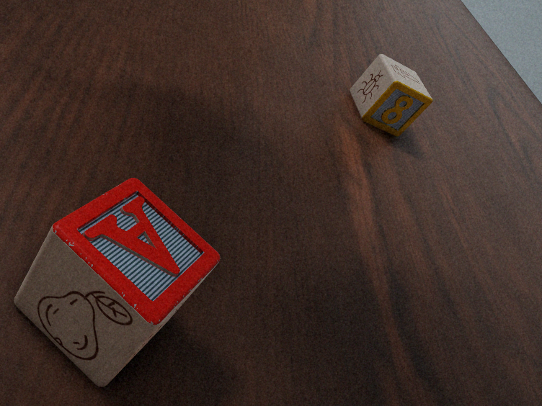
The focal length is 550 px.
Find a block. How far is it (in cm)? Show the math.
Location: (130, 256)
Edge pixels: (48, 338), (170, 209)
Apparent size = sqrt((170 - 48)**2 + (338 - 209)**2) = 178 px
Real size ~ 4.1 cm
Distance = focal length * real size / apparent size = 550 * 4.1 / 178 = 12.7 cm
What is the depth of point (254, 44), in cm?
31.5
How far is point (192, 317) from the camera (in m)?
0.157
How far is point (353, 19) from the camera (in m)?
0.463
